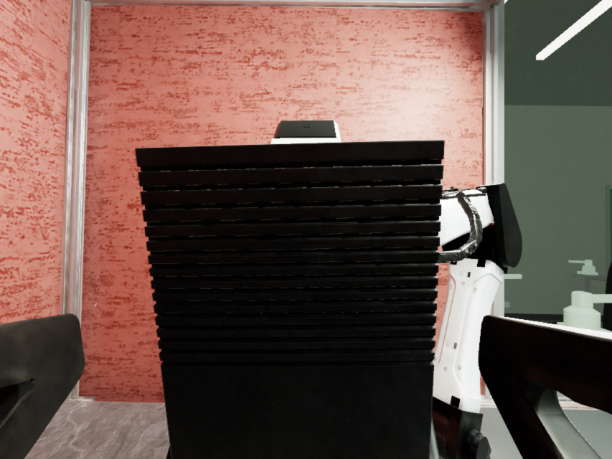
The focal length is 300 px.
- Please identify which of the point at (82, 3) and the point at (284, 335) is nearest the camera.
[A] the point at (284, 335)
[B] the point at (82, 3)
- [A] the point at (284, 335)
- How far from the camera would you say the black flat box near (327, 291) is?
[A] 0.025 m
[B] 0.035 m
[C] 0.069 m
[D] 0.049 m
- [C] 0.069 m
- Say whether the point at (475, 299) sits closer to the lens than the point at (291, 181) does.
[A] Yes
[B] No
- [B] No
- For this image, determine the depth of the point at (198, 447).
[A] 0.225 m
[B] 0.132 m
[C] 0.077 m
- [C] 0.077 m
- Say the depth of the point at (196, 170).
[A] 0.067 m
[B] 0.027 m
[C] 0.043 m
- [A] 0.067 m
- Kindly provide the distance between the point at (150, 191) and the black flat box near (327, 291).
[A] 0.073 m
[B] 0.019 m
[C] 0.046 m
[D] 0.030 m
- [C] 0.046 m
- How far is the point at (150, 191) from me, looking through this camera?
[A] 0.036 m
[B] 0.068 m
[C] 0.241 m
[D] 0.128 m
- [B] 0.068 m
